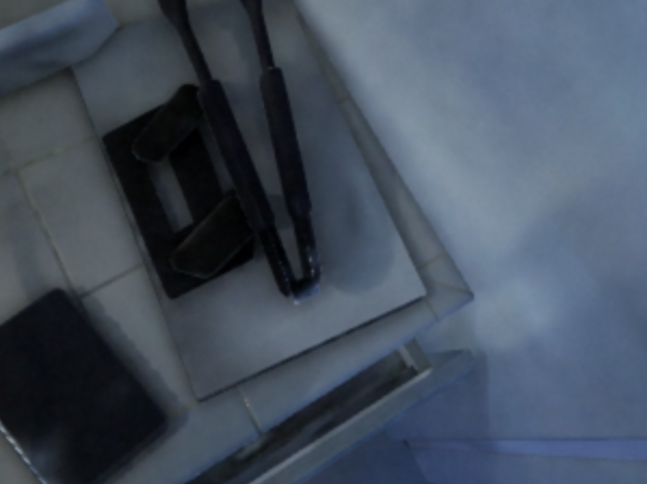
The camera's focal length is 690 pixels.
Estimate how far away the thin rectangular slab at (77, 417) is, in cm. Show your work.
True size ≈ 12.9 cm
Edge pixels: (2, 323), (120, 470)
Size in pixels = √((120 - 2)² + (470 - 323)²) = 189 px
Depth = focal length · true size / size in pixels = 690 · 12.9 / 189 = 47.1 cm
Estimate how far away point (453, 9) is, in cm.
37.4
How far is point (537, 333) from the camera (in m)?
0.476
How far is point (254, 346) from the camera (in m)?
0.502
